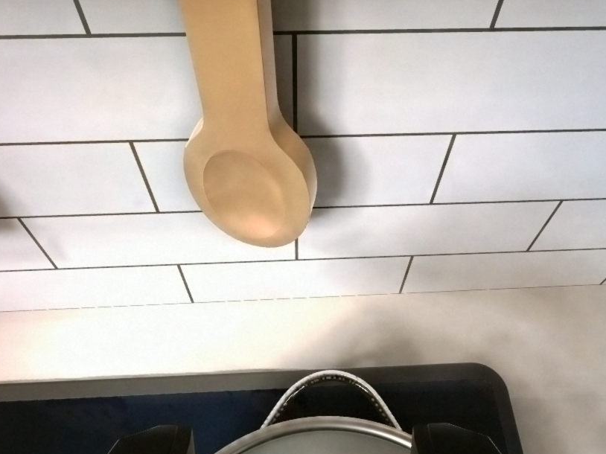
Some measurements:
The wooden spoon located at (243,170) closer than 7.8 cm to the lens? No
Let me know whether the spot at pixel (234,131) is farther from the camera than 21 cm. No
From the camera's point of view, is the spot at pixel (371,405) or the spot at pixel (89,31) farther away? spot at pixel (371,405)
Camera distance of the spot at pixel (336,208)? Answer in centimeters. Just the number. 19.5
How much distance separates the camera from the spot at pixel (72,51)? Answer in centimeters. Just the number. 13.4
Estimate the distance between the camera and the spot at pixel (63,37). Answer in centimeters. Just the number. 13.0
How far apart are the spot at pixel (371,405) and the wooden spoon located at (243,170) in real space, point to point? Answer in centimeters. Just the number. 12.8
how far the spot at pixel (49,40) from the spot at pixel (89,31)
Answer in centimeters. Just the number. 1.1
